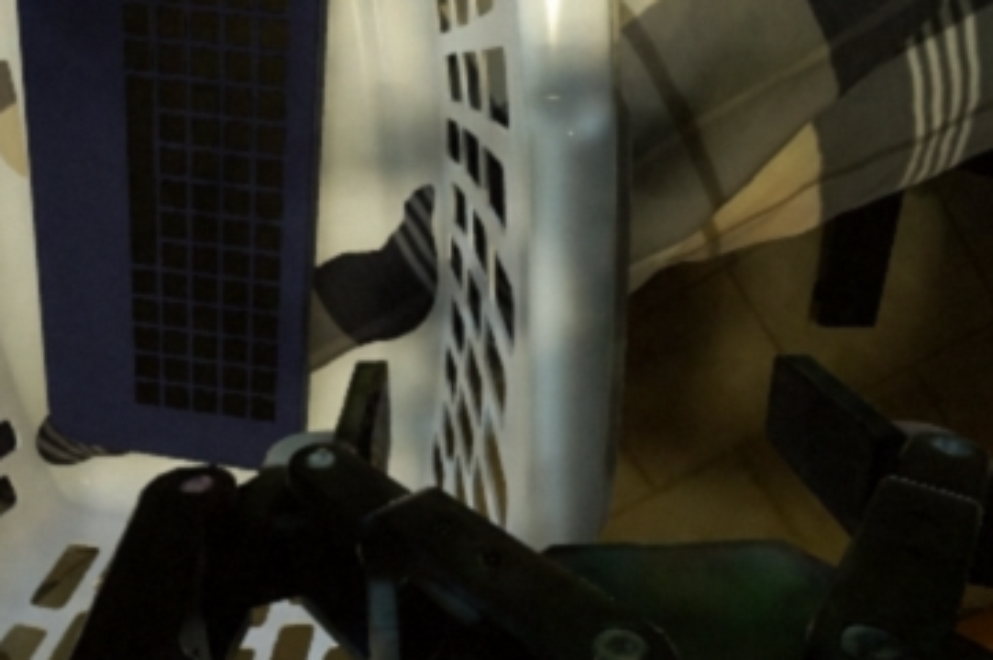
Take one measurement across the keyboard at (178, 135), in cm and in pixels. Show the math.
True span ≈ 17.4 cm
Opposite edges: (25, 128), (321, 142)
Apparent span = √((321 − 25)² + (142 − 128)²) = 296 px
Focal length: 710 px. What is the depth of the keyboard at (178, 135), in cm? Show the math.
Depth = focal length × true span / apparent span = 710 × 17.4 / 296 = 41.7 cm
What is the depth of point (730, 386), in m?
1.184
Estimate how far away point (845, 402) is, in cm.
13.5
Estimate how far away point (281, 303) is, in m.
0.433
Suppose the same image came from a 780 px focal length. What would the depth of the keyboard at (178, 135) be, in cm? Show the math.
Depth = focal length × true span / apparent span = 780 × 17.4 / 296 = 45.9 cm
